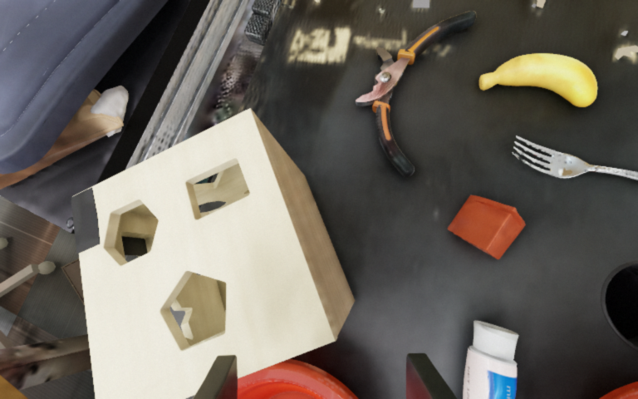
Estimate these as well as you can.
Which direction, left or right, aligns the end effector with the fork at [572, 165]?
right
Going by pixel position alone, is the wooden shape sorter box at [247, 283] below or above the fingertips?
above
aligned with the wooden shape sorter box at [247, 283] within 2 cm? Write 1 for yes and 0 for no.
0
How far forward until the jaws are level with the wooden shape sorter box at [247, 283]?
3.5 cm
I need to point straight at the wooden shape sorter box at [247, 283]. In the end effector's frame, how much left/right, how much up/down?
4.0 cm left, 2.4 cm up
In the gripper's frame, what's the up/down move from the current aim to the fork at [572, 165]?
10.0 cm up
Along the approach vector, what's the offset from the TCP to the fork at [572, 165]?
13.8 cm
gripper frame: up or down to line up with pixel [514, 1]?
up
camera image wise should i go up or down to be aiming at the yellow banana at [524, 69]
up
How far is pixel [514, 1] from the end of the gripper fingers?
40.8 cm
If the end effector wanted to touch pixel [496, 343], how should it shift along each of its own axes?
13.4 cm right, 4.1 cm down, 9.6 cm forward
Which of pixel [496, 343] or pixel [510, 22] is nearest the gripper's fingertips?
pixel [496, 343]
